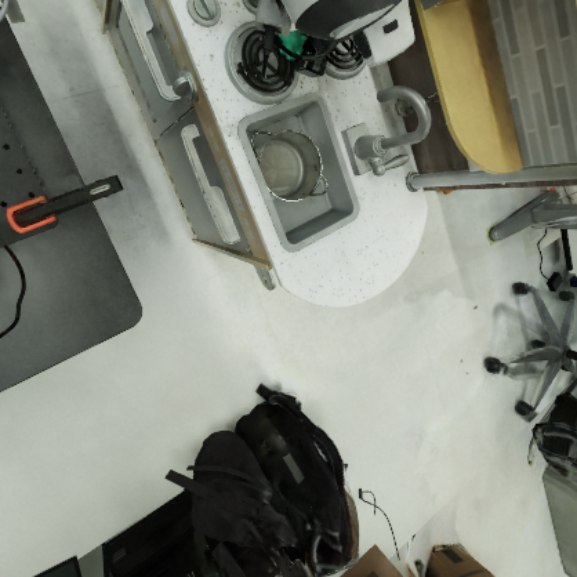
(1) The spot at [474, 191] — depth?
a. 1726 mm
b. 7928 mm
c. 2869 mm
d. 4769 mm
Solution: a.
(2) The silver pot located at [282, 160] and the spot at [53, 460]: distance?
a. 1964 mm
b. 1017 mm
Solution: b.
(3) Is the spot at [90, 75] located more distant from the camera compared to the oven door located at [140, 25]?
a. Yes
b. No
Solution: a.
(4) I want to know how far the silver pot located at [282, 160] is from the camera.
a. 740 mm
b. 1152 mm
Solution: a.
